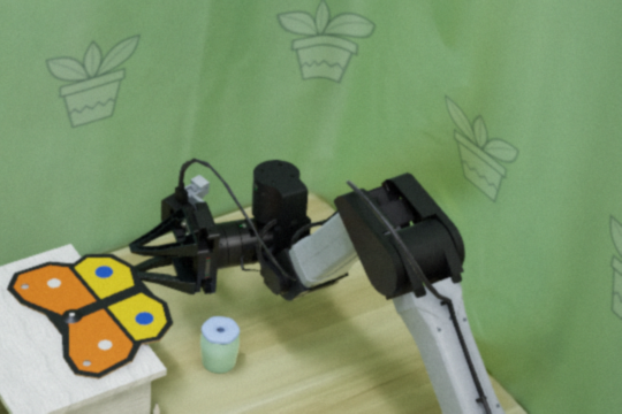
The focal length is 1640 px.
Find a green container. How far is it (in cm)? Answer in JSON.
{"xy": [228, 355], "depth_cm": 199.5}
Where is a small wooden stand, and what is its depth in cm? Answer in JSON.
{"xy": [0, 327], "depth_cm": 191.2}
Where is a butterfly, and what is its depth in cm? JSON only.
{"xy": [119, 313], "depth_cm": 193.3}
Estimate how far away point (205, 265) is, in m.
1.98
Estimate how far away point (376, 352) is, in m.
2.06
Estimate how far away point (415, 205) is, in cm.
176.0
